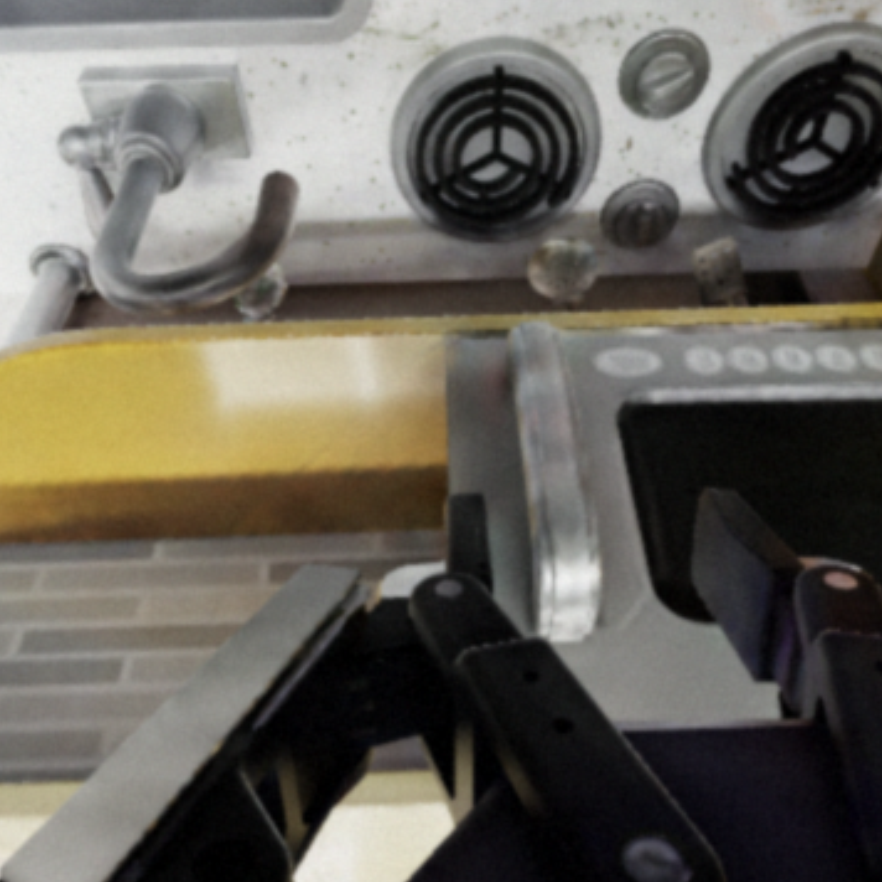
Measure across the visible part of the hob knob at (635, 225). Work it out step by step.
Physical size ≈ 3.4 cm
Opposite edges: (622, 239), (659, 203)
Apparent size = √((659 − 622)² + (239 − 203)²) = 52 px
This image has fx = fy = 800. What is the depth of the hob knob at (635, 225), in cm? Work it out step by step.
Distance = focal length × physical size ÷ apparent size = 800 × 3.4 ÷ 52 = 52.3 cm
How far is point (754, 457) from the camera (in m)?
0.28
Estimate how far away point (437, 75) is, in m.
0.47
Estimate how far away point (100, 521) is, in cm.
39.7
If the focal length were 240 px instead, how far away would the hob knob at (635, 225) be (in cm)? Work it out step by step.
Distance = focal length × physical size ÷ apparent size = 240 × 3.4 ÷ 52 = 15.7 cm
